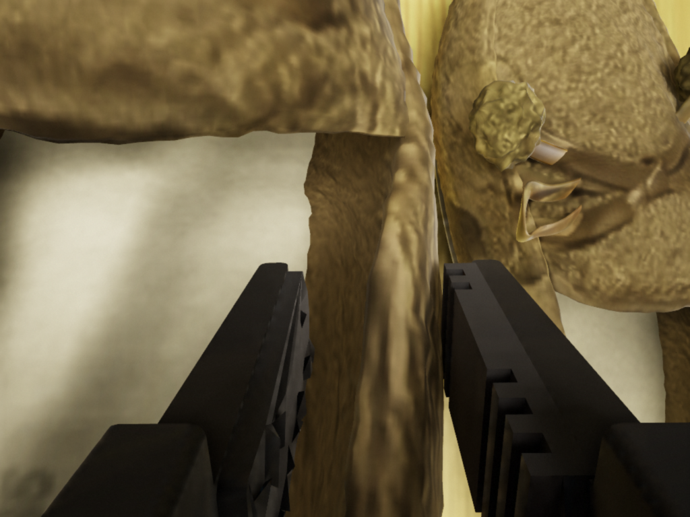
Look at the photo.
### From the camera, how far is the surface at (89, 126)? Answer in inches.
roughly 2.1 inches

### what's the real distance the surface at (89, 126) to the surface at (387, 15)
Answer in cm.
roughly 5.7 centimeters

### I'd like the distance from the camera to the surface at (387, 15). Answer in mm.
roughly 90 millimeters

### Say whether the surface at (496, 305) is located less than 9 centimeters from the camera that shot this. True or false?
true

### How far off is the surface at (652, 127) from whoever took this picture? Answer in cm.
roughly 13.9 centimeters

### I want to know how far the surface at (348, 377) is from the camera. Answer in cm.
roughly 8.1 centimeters

